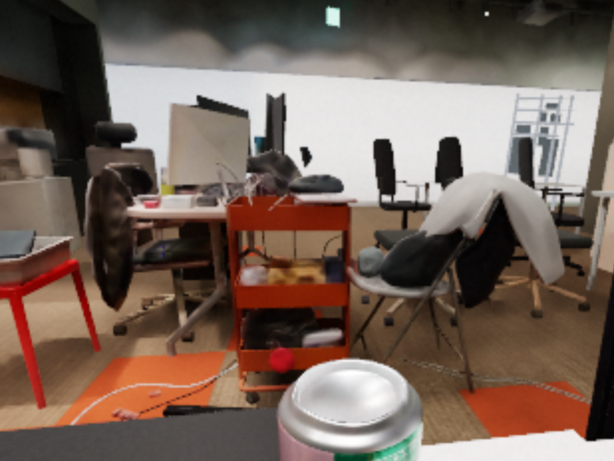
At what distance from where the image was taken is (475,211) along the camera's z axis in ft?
4.665

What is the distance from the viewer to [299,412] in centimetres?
12.7

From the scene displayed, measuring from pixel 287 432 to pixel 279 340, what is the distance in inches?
56.68

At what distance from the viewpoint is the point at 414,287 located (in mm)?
1536

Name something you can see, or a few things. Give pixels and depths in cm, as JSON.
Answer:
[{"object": "green can", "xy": [322, 458], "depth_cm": 11.5}]

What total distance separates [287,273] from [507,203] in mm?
843

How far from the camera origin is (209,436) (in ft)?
1.031

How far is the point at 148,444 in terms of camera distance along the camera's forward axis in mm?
311

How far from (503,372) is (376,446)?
1.839 m

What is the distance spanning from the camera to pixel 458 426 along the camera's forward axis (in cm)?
128.3

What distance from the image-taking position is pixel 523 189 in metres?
1.507

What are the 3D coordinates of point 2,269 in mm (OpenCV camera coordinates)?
(-1002, 168, 1554)

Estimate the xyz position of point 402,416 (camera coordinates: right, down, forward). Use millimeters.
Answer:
(33, 63, 121)

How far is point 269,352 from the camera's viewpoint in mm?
1475
